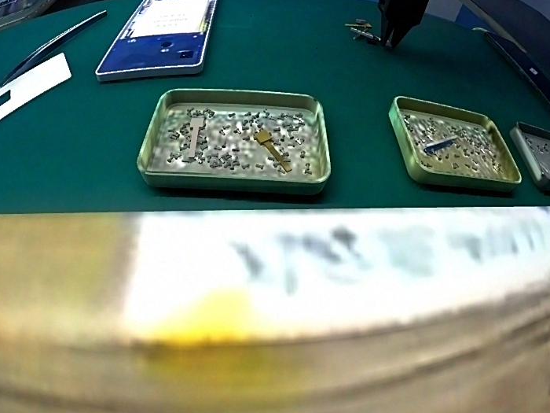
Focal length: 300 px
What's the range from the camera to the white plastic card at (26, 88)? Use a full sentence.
The depth of the white plastic card at (26, 88) is 175 mm.

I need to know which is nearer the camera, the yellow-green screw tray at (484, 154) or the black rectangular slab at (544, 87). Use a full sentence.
Between the yellow-green screw tray at (484, 154) and the black rectangular slab at (544, 87), the one closer to the camera is the yellow-green screw tray.

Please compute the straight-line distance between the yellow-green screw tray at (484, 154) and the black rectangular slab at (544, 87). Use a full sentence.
The segment joining the yellow-green screw tray at (484, 154) and the black rectangular slab at (544, 87) has a length of 243 mm.

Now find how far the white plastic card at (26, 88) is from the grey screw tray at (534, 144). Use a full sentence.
Taking depth into account, the grey screw tray at (534, 144) and the white plastic card at (26, 88) are 431 mm apart.

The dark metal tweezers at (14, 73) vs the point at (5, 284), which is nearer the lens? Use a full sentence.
In this photo, of the dark metal tweezers at (14, 73) and the point at (5, 284), the one closer to the camera is the point at (5, 284).

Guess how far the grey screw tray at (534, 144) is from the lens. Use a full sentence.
The photo places the grey screw tray at (534, 144) at a depth of 194 mm.

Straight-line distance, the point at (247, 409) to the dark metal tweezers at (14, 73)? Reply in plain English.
Straight-line distance, the point at (247, 409) to the dark metal tweezers at (14, 73): 299 mm.

